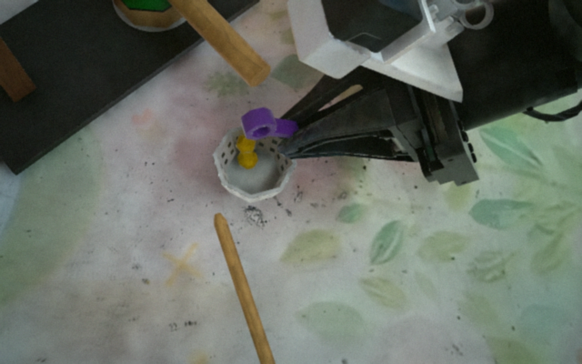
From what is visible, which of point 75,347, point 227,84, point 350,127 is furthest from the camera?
point 227,84

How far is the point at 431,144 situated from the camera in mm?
327

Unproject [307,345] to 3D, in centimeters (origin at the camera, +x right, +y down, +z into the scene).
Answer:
(1.1, 10.7, 38.9)

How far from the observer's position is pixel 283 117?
341 mm

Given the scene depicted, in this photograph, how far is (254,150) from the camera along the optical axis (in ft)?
1.268

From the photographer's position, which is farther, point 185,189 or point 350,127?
point 185,189

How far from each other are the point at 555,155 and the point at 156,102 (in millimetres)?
300

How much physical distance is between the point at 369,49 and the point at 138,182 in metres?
0.228

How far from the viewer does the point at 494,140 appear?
1.465 feet

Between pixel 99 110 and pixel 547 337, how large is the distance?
1.143ft

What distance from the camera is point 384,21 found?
22.7cm

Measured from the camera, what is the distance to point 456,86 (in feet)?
0.907

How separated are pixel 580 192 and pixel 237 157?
25.6 cm

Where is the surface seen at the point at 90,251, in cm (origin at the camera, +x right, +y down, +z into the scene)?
(-13.5, 4.7, 39.9)

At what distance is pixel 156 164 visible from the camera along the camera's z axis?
42.2 centimetres

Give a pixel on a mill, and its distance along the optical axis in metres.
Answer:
(228, 49), 0.394 metres

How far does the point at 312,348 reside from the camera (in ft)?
1.275
